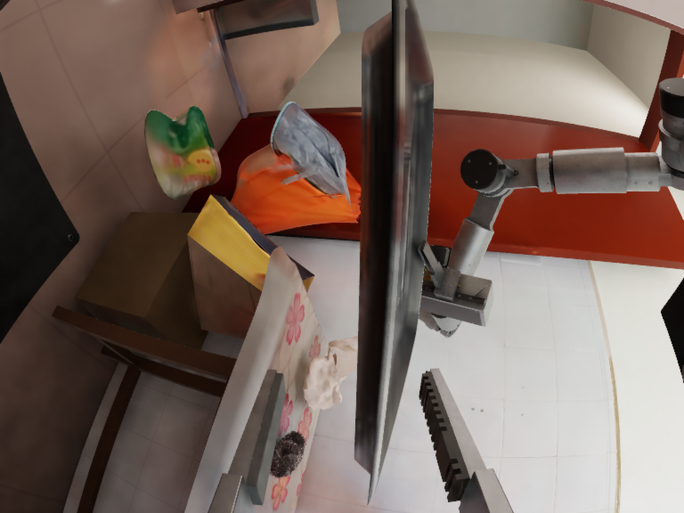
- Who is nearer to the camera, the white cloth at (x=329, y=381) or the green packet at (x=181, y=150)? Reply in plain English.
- I'd say the white cloth.
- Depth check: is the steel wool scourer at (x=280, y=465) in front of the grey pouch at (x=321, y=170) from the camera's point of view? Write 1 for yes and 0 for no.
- 1
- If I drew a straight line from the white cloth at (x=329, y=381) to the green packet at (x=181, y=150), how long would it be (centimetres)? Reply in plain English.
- The distance is about 64.5 centimeters.
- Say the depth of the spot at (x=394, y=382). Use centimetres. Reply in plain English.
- Roughly 29.9 centimeters.
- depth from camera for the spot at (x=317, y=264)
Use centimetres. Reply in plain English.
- Roughly 112.4 centimeters from the viewpoint.
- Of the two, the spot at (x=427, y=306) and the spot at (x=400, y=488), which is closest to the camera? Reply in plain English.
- Going with the spot at (x=427, y=306).
